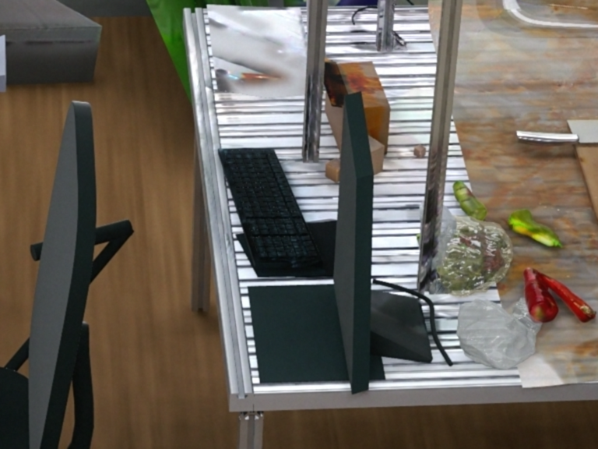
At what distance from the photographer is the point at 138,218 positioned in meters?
5.80

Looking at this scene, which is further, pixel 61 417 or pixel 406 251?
pixel 406 251

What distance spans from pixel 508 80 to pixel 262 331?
940mm

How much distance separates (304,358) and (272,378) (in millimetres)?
76

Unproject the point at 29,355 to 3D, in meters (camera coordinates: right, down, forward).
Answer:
(-0.478, 0.232, 4.480)

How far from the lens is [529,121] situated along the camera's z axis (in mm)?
4856

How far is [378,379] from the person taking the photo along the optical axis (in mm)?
4215

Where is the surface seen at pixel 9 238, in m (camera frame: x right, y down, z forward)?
(-0.656, 0.033, 5.722)

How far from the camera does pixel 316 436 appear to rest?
522.8 centimetres

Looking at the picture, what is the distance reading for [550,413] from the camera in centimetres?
531.8

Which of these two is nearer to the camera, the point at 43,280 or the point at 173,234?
the point at 43,280

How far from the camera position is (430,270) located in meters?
4.39

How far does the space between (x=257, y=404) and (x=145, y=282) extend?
1458 mm

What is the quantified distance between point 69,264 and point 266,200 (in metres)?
0.66

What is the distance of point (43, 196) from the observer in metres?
5.86

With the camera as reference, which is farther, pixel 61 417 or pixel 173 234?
pixel 173 234

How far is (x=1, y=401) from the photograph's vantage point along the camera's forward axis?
4.54 metres
